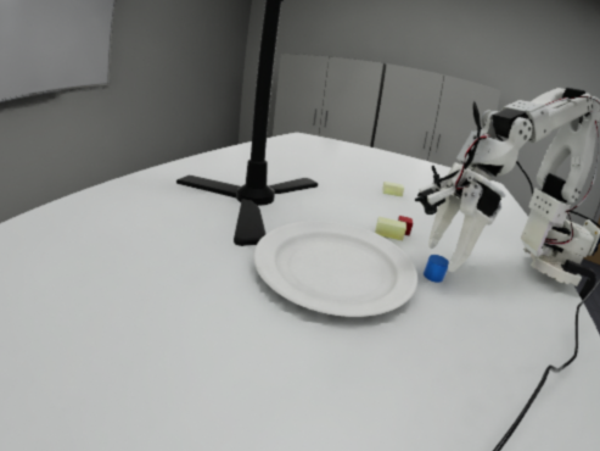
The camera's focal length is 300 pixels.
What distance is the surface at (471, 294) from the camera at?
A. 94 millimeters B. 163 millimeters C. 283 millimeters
C
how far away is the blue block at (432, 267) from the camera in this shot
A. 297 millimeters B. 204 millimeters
A
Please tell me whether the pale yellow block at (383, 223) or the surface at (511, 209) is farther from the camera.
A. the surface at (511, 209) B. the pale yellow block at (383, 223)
A
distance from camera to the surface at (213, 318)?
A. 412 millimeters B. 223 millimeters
B
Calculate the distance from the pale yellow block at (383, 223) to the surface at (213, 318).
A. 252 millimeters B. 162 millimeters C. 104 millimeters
A
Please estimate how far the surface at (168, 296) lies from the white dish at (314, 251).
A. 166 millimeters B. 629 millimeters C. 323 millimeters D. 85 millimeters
A
